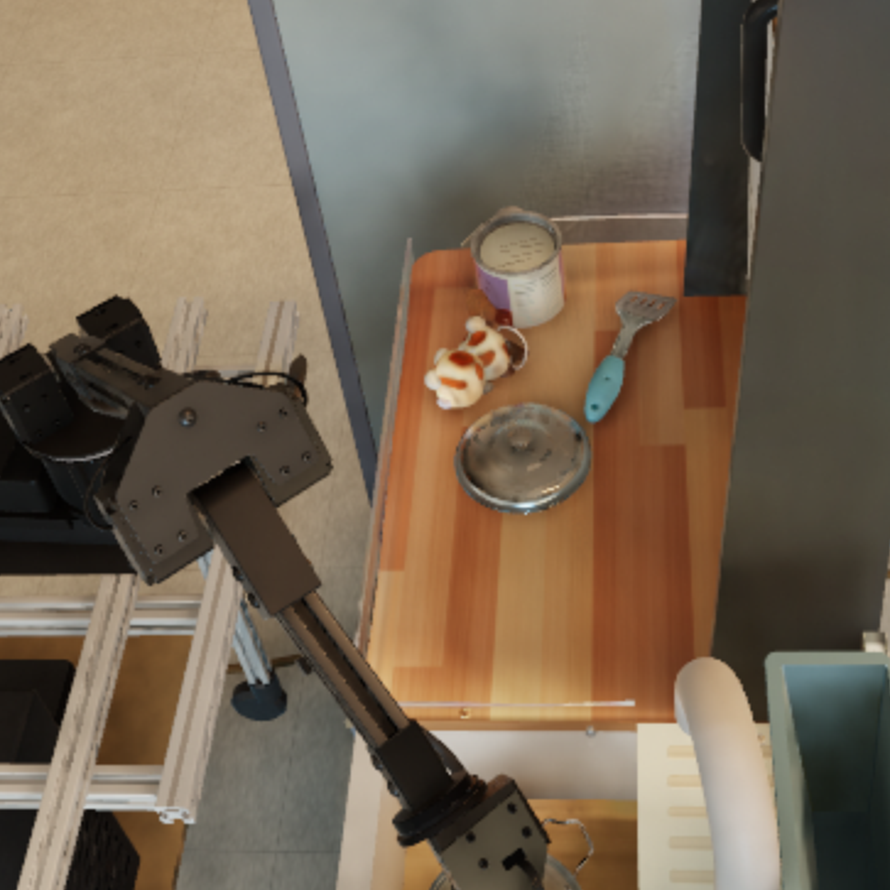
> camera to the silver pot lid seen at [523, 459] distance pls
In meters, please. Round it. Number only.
0.98
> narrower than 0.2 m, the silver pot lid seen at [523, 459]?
Yep.
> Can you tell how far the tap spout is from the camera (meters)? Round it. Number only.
0.60
